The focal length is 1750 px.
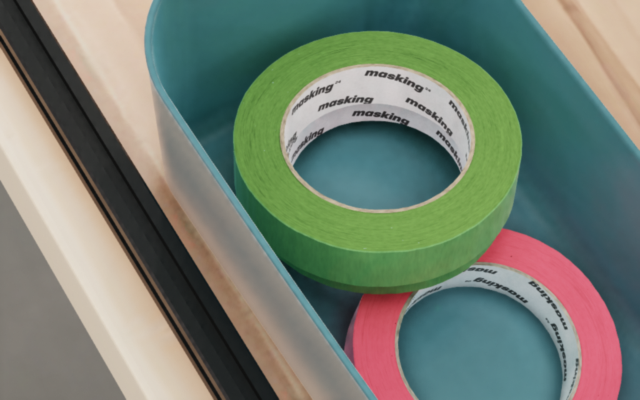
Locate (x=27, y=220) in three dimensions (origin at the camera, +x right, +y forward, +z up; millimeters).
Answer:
(-135, 812, -9)

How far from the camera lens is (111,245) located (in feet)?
2.566

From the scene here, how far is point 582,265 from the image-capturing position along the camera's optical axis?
810mm

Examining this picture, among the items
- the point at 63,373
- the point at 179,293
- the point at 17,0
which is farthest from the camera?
the point at 63,373

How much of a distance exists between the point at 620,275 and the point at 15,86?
0.290 m

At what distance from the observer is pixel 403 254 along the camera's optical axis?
0.712 metres

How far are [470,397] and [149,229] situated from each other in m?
0.160

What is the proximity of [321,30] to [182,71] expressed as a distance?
0.267 feet

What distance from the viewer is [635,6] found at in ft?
2.892

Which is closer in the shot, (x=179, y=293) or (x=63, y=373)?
(x=179, y=293)

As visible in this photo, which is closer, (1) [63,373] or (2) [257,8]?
(2) [257,8]

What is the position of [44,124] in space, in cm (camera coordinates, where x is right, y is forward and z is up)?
(-12.6, 80.3, 3.4)

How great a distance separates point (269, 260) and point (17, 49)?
0.652 feet

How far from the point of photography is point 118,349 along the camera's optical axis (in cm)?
76.3

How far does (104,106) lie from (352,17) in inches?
4.85

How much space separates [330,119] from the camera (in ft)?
2.660

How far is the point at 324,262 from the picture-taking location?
0.723m

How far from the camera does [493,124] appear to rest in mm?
753

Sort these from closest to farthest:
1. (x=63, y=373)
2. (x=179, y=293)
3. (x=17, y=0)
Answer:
(x=179, y=293) < (x=17, y=0) < (x=63, y=373)

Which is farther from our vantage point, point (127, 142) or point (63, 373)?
point (63, 373)

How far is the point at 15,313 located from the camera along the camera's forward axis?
166.0 cm

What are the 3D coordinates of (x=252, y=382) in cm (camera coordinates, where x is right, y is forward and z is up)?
(-2.9, 74.3, -7.8)

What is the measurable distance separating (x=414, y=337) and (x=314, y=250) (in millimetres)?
88
